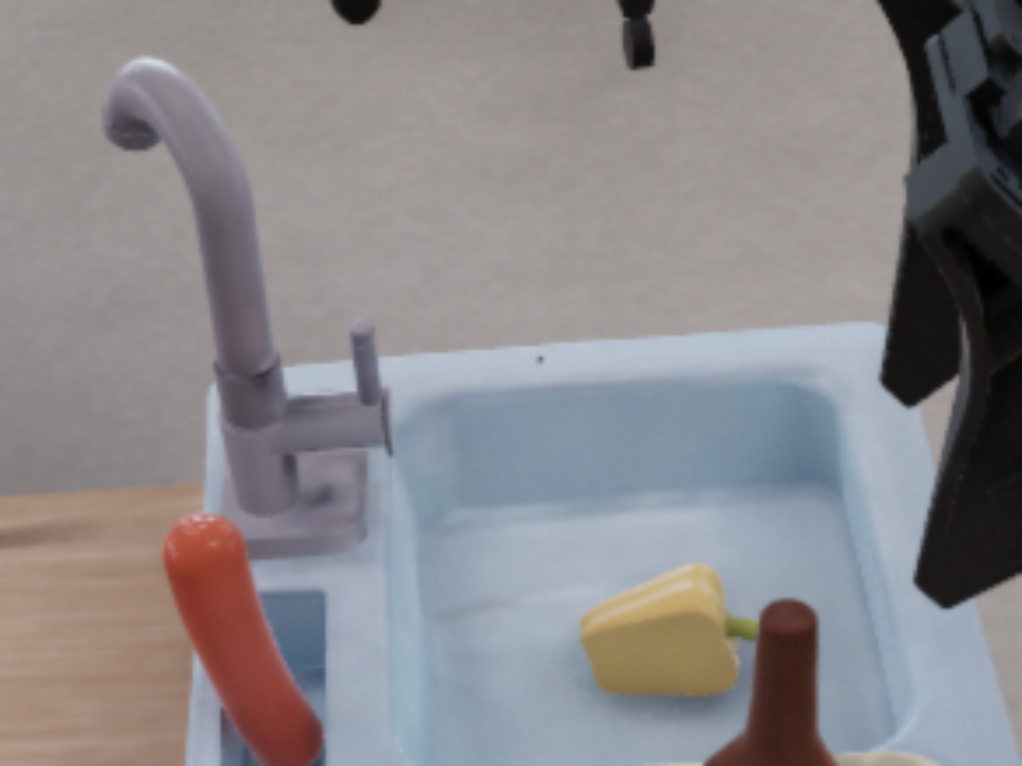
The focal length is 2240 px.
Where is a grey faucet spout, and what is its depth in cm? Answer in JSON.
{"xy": [246, 330], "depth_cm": 75.4}
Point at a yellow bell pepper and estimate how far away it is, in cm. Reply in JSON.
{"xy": [687, 648], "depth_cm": 79.4}
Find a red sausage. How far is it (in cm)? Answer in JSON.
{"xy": [204, 582], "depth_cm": 70.1}
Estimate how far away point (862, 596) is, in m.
0.837
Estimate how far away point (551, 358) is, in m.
0.876
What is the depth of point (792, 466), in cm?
88.3
